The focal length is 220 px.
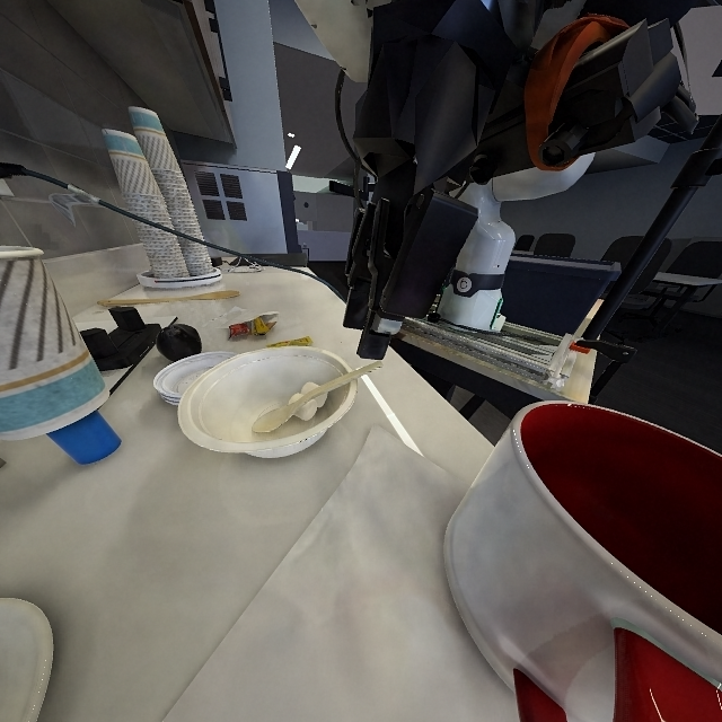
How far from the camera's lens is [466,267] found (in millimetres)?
505

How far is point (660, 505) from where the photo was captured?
0.340ft

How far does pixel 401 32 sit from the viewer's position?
0.098 metres

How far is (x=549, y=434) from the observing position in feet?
0.409

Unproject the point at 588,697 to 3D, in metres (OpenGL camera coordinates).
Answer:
(0.078, -0.116, -0.075)

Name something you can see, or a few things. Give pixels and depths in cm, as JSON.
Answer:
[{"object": "spoon", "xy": [280, 419], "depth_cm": 23.0}, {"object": "round tray", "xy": [193, 281], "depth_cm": 67.9}]

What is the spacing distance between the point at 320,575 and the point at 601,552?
141 mm

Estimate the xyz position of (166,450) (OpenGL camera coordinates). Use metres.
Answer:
(-0.182, -0.084, -0.202)

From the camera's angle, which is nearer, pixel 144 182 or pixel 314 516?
pixel 314 516

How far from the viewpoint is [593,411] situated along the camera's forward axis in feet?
0.368

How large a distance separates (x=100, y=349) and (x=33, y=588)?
0.883 ft

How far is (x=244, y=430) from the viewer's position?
22.4 cm

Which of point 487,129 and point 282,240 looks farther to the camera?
point 282,240

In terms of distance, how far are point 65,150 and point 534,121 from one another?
3.235 ft

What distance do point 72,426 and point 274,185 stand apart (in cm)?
156.4

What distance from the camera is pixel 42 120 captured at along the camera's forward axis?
1.570 feet

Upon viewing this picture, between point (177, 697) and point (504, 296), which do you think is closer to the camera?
point (177, 697)

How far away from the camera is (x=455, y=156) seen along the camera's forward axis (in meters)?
0.114
